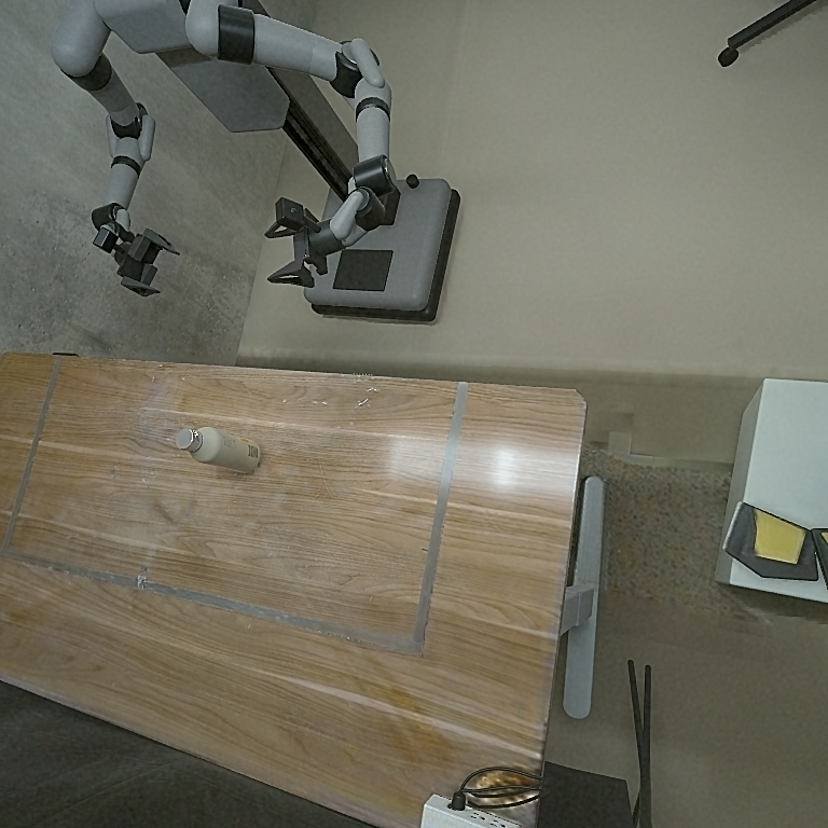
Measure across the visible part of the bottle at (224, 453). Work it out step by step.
Physical span ≈ 6.2 cm
Opposite edges: (220, 467), (231, 435)
Span in pixels = sqrt((231 - 220)^2 + (467 - 435)^2) = 34 px
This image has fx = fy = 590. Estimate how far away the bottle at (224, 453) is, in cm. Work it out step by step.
Depth = focal length * physical span / span in pixels = 590 * 6.2 / 34 = 107.6 cm
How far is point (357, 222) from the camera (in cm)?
101.6
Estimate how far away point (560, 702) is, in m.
1.674
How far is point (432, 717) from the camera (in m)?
0.946
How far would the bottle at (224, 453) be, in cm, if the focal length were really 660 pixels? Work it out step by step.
Depth = focal length * physical span / span in pixels = 660 * 6.2 / 34 = 120.4 cm
